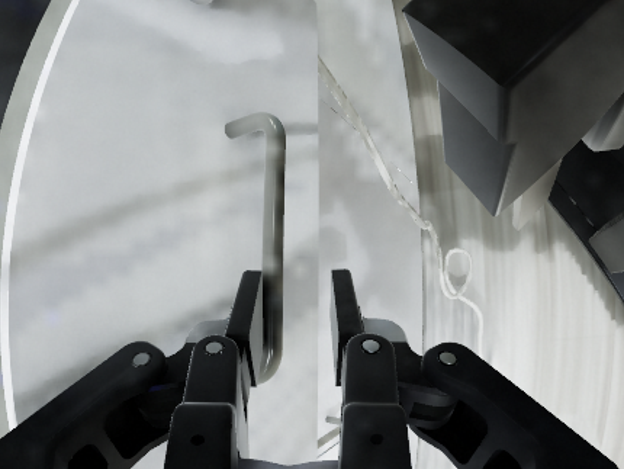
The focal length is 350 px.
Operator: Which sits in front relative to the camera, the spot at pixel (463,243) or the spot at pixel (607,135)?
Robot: the spot at pixel (607,135)
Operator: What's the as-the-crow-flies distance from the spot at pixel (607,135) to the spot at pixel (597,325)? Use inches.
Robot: 28.6 in
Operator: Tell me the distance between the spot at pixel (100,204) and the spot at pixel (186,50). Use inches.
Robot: 3.0 in
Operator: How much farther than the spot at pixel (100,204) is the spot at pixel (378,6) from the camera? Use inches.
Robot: 23.2 in
